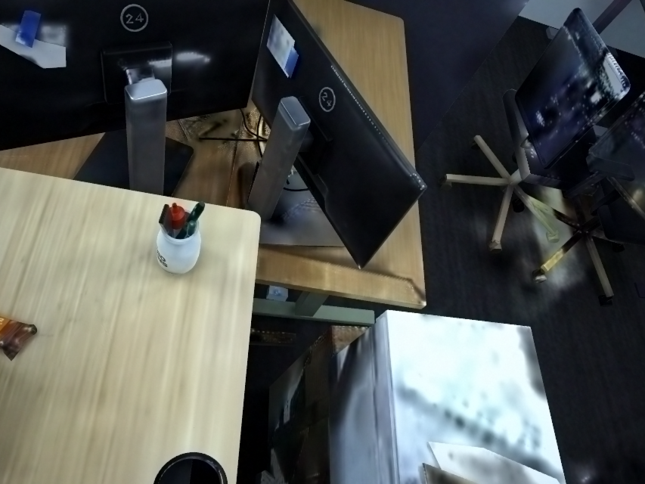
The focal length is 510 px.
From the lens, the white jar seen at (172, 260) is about 77.1 centimeters away.
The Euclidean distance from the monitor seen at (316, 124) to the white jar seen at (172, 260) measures 40.9 centimeters.
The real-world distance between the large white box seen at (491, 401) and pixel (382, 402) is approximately 21.1 centimeters.
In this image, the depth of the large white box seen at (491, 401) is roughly 93.3 centimeters.
